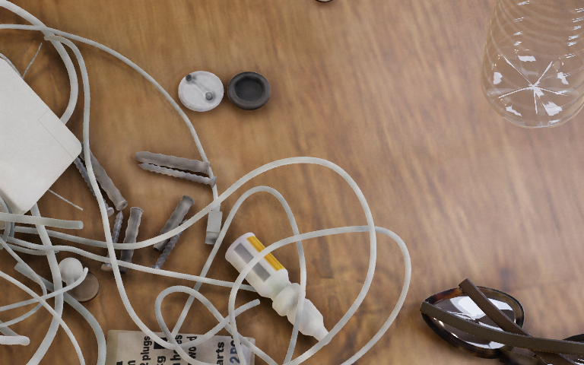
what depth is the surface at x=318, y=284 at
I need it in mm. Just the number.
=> 1027
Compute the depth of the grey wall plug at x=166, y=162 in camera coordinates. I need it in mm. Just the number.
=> 1056
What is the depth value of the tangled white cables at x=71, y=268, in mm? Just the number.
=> 1004
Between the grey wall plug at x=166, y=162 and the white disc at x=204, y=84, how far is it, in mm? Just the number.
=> 59
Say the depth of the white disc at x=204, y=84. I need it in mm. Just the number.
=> 1087
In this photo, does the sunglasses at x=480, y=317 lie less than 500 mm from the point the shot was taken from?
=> no
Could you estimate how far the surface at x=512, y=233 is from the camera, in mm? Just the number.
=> 1051
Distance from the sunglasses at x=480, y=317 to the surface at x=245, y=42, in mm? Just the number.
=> 228
